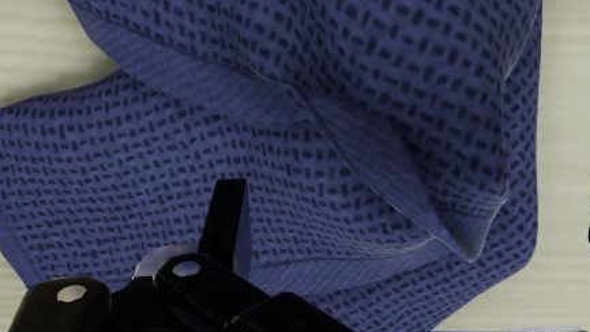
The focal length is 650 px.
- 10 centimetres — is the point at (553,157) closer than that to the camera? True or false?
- False.
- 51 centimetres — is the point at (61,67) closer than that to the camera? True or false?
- True.
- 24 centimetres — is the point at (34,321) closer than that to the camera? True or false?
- True.
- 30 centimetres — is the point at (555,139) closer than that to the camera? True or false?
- True.
